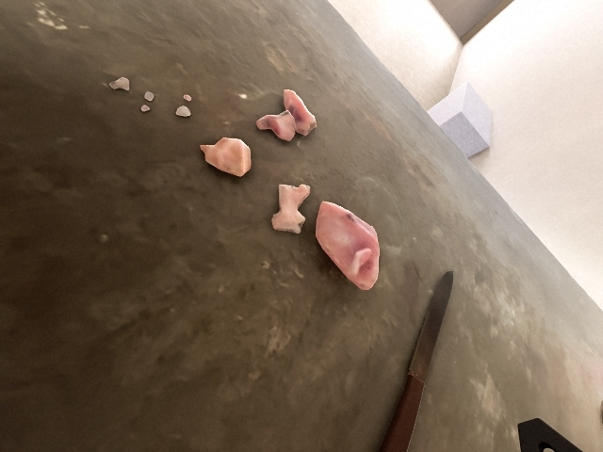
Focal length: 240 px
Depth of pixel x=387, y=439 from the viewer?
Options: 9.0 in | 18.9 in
9.0 in
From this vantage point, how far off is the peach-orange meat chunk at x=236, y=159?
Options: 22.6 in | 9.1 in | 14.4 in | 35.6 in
9.1 in
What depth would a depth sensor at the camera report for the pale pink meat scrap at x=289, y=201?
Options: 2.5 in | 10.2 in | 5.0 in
10.2 in
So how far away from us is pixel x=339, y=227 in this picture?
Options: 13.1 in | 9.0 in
9.0 in
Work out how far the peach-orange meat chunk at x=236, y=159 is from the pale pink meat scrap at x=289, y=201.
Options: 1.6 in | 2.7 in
2.7 in
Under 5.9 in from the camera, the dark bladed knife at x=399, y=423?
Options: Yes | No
No
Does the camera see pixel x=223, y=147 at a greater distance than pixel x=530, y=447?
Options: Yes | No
Yes
